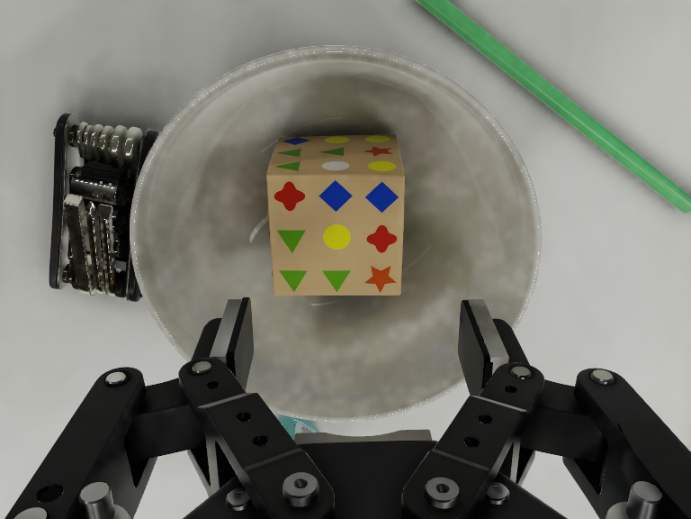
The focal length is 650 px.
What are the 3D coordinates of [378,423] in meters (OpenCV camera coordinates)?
(0.019, 0.096, 0.377)

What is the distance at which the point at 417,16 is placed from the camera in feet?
0.932

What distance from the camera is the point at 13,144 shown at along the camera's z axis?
1.006 feet

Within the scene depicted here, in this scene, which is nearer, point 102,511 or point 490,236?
point 102,511

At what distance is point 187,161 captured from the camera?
26.2 cm

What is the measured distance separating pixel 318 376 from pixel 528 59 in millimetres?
171

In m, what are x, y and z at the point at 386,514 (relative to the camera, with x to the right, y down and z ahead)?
(0.008, 0.048, 0.123)

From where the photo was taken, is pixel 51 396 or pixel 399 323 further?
pixel 51 396

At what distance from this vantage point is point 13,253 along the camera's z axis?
330mm

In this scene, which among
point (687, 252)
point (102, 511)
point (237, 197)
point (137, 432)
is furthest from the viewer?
point (687, 252)

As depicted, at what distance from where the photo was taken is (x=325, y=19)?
0.284 m

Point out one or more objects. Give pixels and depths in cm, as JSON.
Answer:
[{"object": "puzzle cube", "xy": [321, 230], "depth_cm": 25.7}, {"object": "green straw", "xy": [663, 187], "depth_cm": 30.9}]

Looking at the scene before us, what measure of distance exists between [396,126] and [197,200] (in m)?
0.094

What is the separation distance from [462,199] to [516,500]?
7.25 inches

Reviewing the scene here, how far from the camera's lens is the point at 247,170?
0.299 metres

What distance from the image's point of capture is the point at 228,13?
11.15 inches

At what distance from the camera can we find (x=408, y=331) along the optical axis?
0.994 feet

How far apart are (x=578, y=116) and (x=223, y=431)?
230 millimetres
